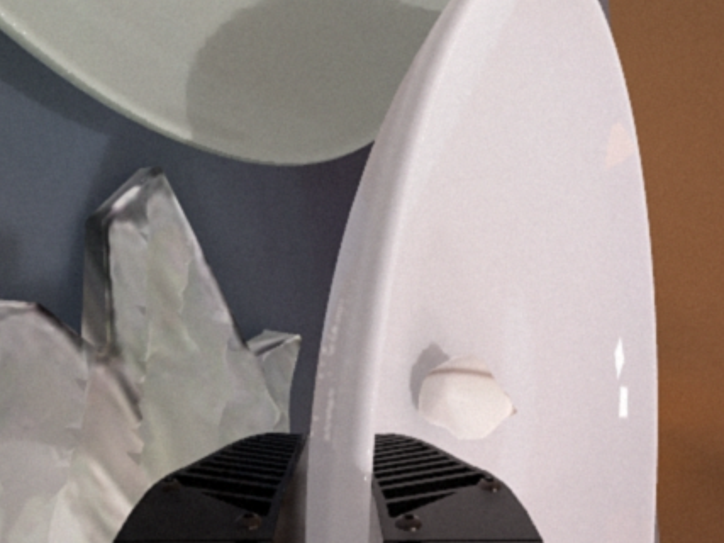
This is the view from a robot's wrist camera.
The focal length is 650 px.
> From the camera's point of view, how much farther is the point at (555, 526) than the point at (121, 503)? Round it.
Around 5 inches
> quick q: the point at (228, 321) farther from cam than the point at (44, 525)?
Yep
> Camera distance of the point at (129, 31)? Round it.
Around 8 inches
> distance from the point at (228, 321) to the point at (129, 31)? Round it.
Around 4 inches
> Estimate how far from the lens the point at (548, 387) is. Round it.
Around 13 inches
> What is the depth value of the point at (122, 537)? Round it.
Around 4 inches
